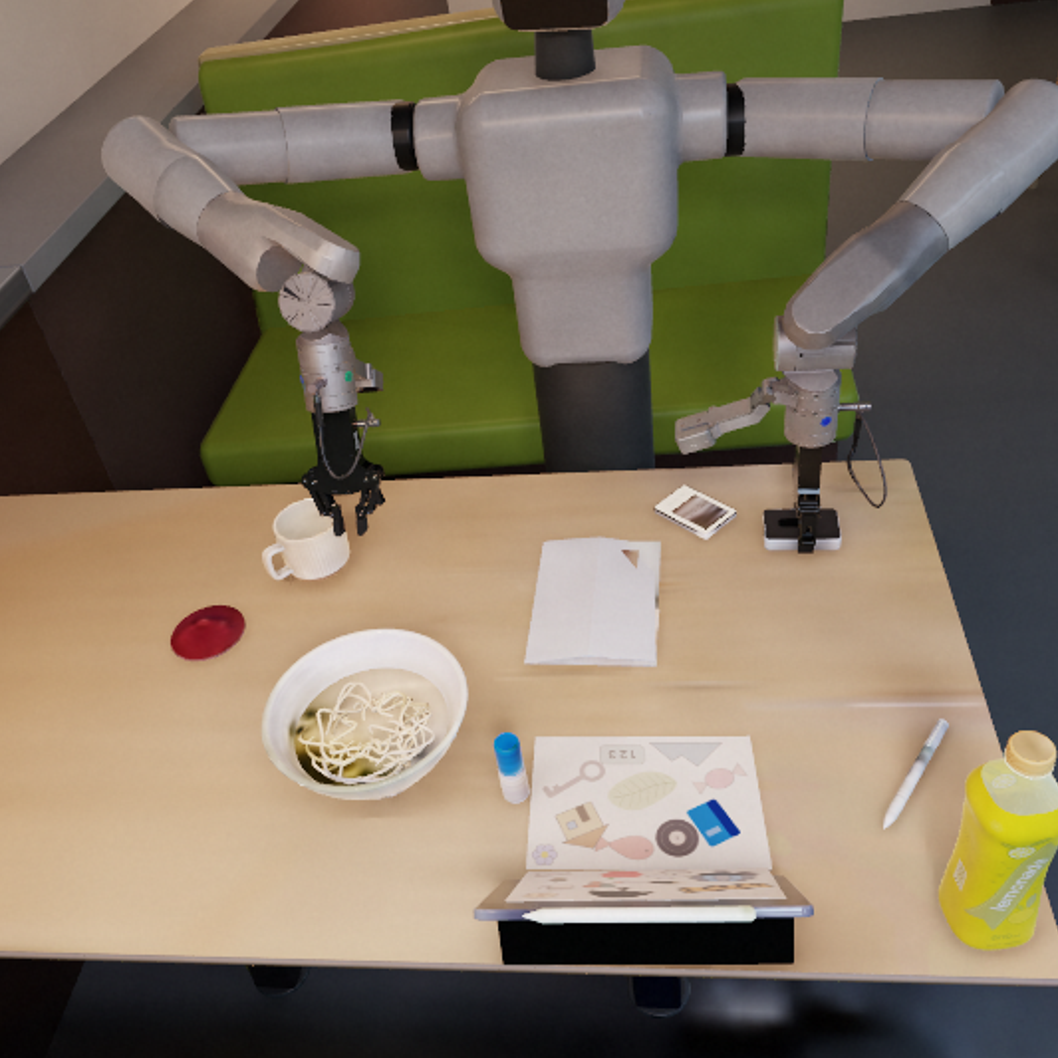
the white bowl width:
21 centimetres
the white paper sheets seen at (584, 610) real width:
15 centimetres
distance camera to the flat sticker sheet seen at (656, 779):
104 centimetres
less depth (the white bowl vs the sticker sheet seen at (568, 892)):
the sticker sheet
